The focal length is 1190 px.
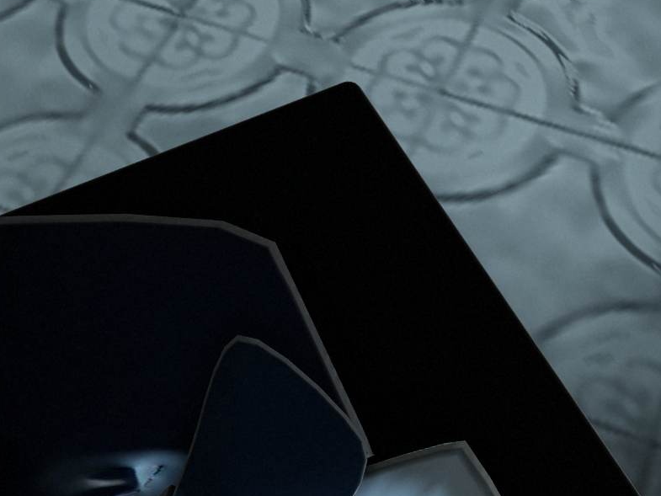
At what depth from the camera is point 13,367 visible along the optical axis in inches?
23.92

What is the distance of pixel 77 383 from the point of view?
59.6cm

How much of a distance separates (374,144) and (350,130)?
0.019 metres

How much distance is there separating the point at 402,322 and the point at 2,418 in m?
0.222

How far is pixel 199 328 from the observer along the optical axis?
62.4 centimetres

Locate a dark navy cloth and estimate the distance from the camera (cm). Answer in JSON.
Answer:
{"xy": [246, 456], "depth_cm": 52.0}

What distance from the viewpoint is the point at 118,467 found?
1.894 ft

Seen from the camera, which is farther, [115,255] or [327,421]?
[115,255]

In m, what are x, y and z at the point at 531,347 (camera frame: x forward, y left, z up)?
(0.655, -0.111, -0.055)

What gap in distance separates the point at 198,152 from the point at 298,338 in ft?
0.541

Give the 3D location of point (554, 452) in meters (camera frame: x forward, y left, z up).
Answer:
(0.617, -0.117, -0.107)

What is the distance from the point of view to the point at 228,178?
0.730 meters

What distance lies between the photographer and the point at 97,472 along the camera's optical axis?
57.6 centimetres

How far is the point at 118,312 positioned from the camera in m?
0.630

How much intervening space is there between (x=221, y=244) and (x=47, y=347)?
0.117 meters

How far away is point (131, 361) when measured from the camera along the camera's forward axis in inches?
23.82

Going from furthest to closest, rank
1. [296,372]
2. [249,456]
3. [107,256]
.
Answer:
[107,256] > [296,372] > [249,456]

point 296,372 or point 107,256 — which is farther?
point 107,256
